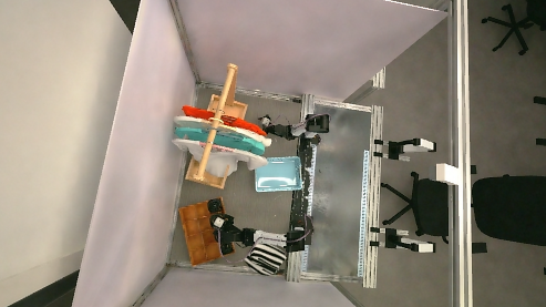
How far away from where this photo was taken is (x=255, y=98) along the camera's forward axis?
5.739 ft

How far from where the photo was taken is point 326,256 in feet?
5.501

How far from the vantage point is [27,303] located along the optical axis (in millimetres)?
643

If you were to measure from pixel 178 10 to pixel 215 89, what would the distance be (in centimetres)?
70.0

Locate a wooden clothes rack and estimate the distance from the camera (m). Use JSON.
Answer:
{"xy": [230, 104], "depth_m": 1.668}

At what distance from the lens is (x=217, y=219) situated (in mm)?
1332

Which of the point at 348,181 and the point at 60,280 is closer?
the point at 60,280

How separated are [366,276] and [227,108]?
1.445m

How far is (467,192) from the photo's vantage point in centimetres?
77.4

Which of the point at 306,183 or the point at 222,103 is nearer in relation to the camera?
the point at 222,103

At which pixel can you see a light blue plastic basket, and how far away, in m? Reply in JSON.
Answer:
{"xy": [277, 175], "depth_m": 1.694}

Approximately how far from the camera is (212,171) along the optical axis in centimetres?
159.2

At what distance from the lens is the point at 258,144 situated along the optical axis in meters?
1.321

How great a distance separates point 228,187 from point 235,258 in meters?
0.439

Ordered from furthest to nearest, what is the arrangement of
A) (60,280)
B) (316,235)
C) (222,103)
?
1. (316,235)
2. (222,103)
3. (60,280)

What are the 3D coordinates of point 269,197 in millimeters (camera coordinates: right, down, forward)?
(-23, 289, 1672)

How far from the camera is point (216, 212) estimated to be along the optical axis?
1.545 m

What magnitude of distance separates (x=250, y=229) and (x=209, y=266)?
468mm

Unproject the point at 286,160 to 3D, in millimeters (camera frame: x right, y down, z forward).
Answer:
(87, 44, 1706)
